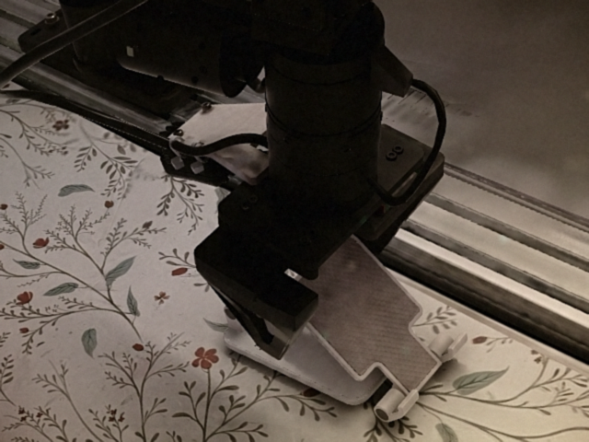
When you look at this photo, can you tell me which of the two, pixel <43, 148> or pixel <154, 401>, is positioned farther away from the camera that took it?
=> pixel <43, 148>
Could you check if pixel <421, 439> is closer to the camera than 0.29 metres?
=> no
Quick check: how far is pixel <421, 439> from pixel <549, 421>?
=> 0.071 metres
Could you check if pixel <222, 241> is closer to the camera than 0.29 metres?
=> no
